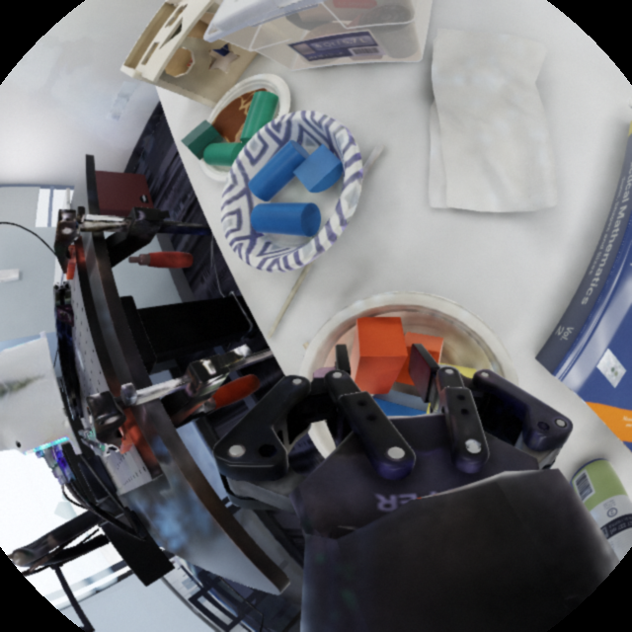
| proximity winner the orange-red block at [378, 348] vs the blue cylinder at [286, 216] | The orange-red block |
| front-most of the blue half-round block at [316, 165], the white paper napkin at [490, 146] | The white paper napkin |
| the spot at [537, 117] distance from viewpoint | 10.7 cm |
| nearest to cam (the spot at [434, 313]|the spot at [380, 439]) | The spot at [380, 439] |
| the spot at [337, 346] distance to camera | 16.0 cm |
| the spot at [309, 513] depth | 5.7 cm |
